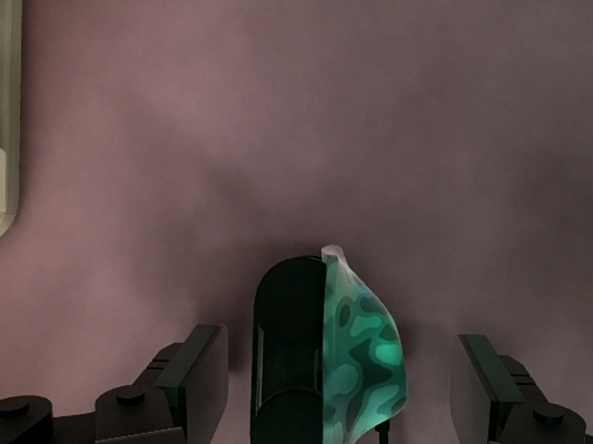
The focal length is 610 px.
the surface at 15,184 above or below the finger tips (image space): above
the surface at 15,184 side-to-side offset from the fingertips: left by 3.4 inches
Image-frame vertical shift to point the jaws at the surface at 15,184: up
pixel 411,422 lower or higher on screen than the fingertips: lower
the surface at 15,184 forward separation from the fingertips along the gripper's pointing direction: 0.7 inches
